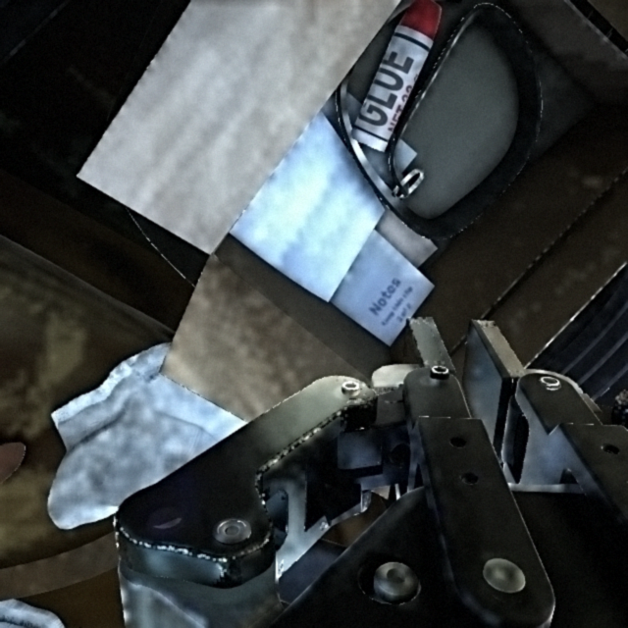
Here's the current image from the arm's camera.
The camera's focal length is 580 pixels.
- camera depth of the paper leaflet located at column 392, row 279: 57.9 centimetres
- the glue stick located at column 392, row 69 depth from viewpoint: 50.8 centimetres
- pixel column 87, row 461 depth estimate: 63.2 centimetres
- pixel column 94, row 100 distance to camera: 95.5 centimetres
